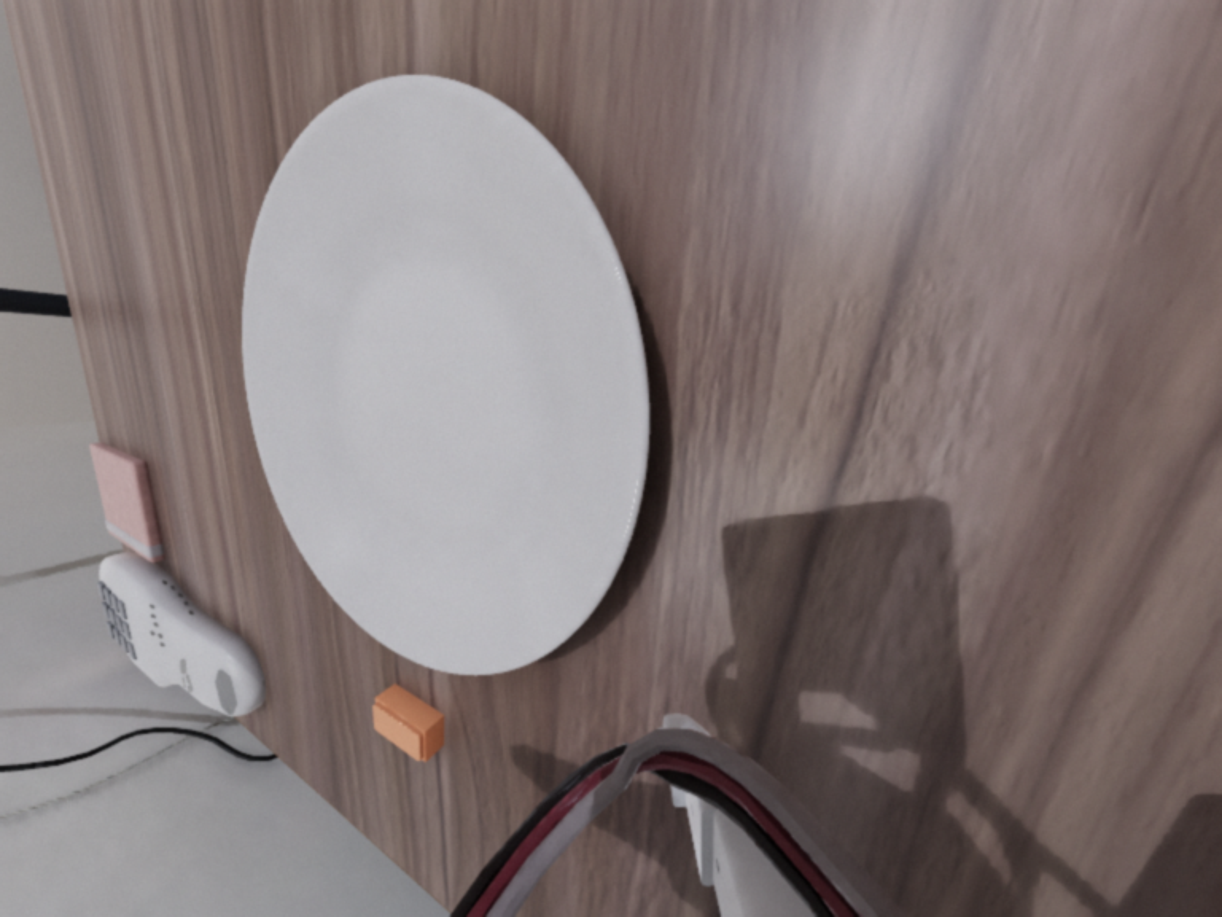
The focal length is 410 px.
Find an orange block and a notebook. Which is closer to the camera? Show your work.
Orange block: pixel (409, 715), depth ≈ 17.5 cm
Notebook: pixel (124, 497), depth ≈ 29.8 cm
Comparison: 17.5 < 29.8
Closer to the camera: orange block
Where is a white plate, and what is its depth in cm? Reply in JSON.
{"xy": [446, 484], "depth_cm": 14.1}
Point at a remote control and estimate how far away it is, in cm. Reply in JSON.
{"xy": [156, 637], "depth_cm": 28.0}
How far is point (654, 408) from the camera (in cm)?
10.8
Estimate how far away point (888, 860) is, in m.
0.101
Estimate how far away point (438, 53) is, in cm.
12.0
